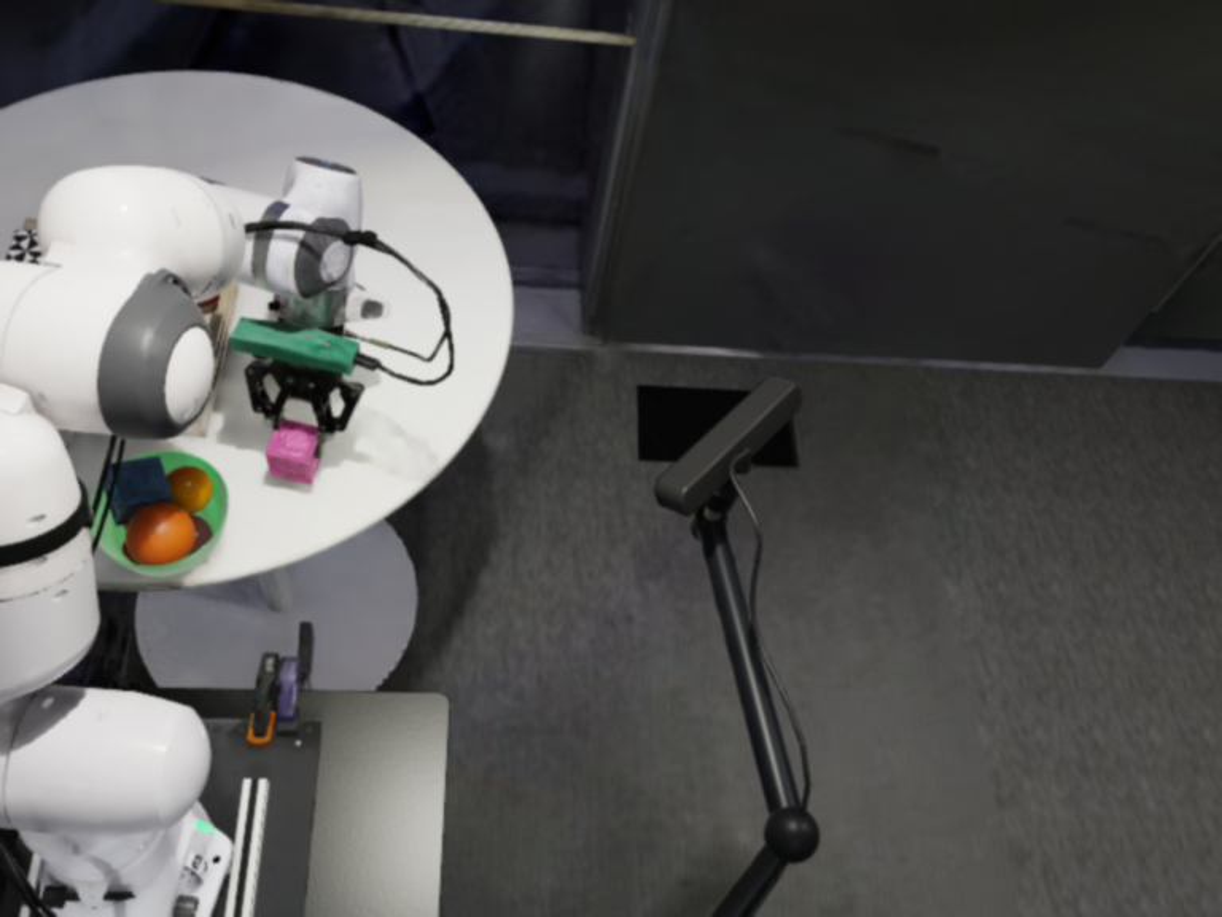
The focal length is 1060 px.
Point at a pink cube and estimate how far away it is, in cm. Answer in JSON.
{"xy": [293, 465], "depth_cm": 128.7}
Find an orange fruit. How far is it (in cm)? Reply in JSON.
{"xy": [145, 534], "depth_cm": 115.6}
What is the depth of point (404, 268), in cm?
155.3
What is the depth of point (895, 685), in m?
2.481
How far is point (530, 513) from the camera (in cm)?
258.2
